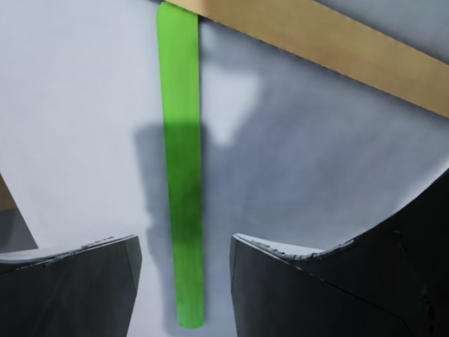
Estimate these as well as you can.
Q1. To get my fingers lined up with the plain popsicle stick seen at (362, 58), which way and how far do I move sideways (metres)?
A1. Right 0.045 m

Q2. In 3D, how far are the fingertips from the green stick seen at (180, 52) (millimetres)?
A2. 53 mm

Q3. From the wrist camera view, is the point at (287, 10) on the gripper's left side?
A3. No

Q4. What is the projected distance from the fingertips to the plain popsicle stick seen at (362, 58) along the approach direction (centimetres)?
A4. 0.6 cm

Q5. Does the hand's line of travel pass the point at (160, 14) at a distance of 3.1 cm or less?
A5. No

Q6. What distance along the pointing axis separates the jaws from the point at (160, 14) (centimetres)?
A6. 0.7 cm

